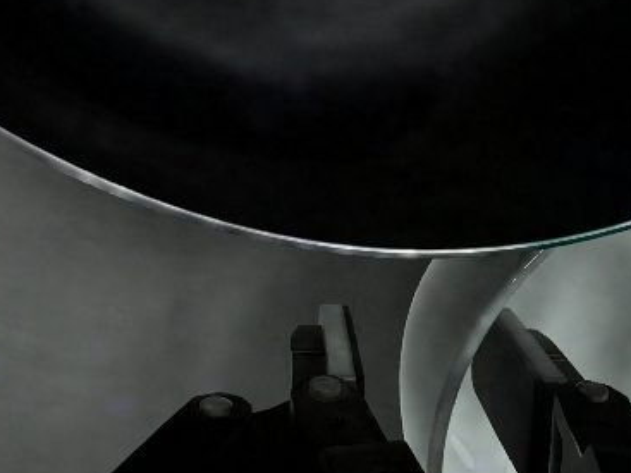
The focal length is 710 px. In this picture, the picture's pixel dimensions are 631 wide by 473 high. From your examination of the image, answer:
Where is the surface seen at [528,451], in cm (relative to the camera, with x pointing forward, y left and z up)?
(13.7, -4.0, -4.0)

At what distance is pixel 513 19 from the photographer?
20.4 centimetres

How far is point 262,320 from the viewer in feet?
0.722

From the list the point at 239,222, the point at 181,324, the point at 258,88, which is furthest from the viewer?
the point at 181,324

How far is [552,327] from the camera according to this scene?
240 millimetres

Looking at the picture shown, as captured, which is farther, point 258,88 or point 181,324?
point 181,324

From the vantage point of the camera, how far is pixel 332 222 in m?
0.116

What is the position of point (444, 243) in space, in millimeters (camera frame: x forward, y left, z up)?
(111, -20, -1)

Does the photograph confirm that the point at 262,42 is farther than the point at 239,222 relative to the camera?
Yes

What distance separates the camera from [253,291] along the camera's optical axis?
0.711 ft

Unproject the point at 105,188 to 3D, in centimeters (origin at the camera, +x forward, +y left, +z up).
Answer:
(9.3, 2.8, 0.6)

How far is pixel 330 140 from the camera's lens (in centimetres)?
18.5

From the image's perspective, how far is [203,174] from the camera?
5.04 inches

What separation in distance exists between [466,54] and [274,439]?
13.0cm

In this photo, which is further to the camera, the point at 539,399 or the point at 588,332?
the point at 588,332

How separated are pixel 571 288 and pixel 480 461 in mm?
63

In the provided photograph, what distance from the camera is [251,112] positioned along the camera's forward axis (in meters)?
0.185

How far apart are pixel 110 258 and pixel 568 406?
13.1 cm

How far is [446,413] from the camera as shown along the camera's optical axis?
6.02 inches

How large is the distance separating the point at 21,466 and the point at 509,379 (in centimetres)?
15.0

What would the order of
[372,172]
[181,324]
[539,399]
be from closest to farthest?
[539,399]
[372,172]
[181,324]

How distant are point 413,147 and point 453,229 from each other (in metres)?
0.067

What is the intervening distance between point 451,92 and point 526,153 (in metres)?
0.046
